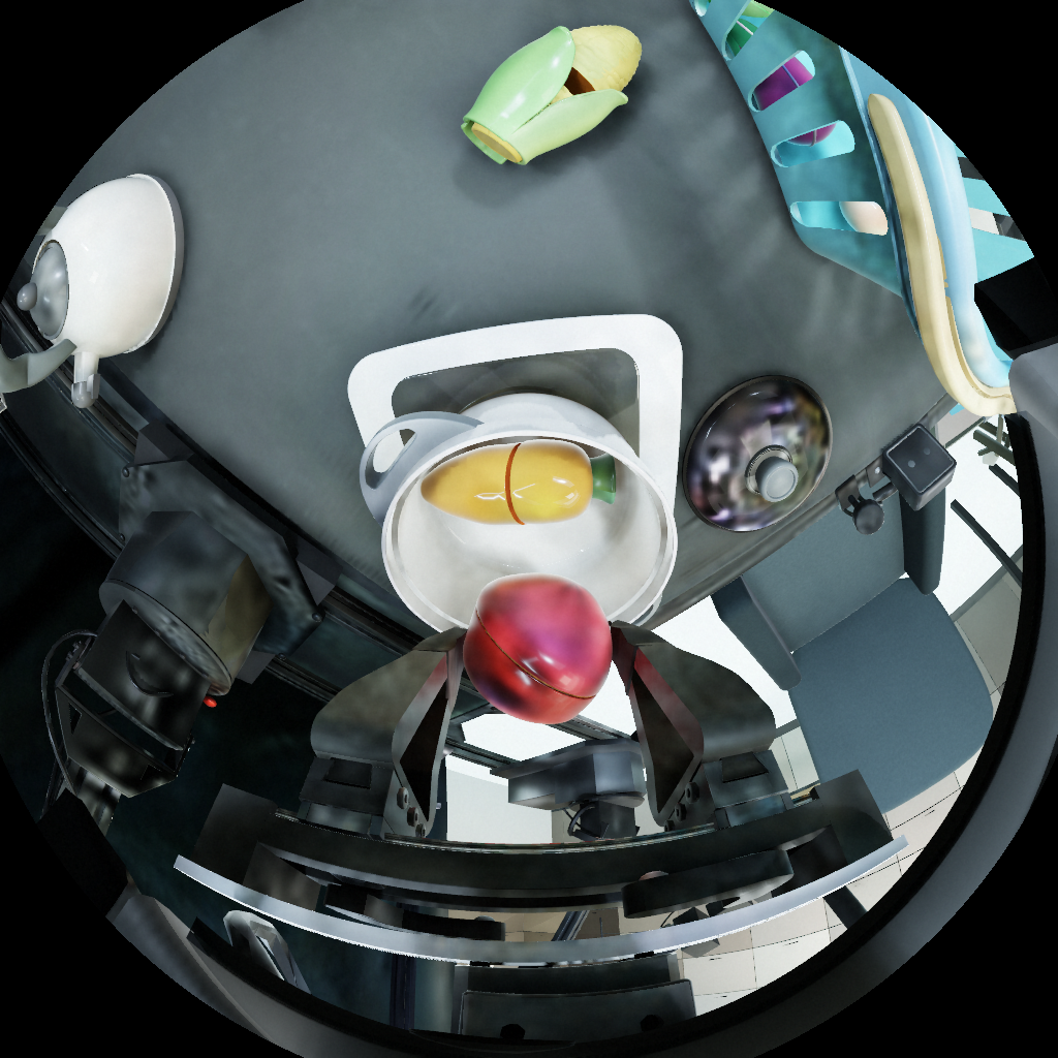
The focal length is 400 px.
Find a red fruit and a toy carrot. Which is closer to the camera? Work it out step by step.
Red fruit: at (511, 609), depth ≈ 12.0 cm
Toy carrot: at (568, 470), depth ≈ 15.3 cm
Compare the depths: 12.0 < 15.3
Answer: red fruit
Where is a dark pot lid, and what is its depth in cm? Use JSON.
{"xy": [756, 448], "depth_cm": 20.5}
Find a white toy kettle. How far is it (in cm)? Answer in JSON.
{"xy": [133, 319], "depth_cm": 12.1}
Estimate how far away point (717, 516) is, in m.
0.240
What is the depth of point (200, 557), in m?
0.195
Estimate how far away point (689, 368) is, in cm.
19.1
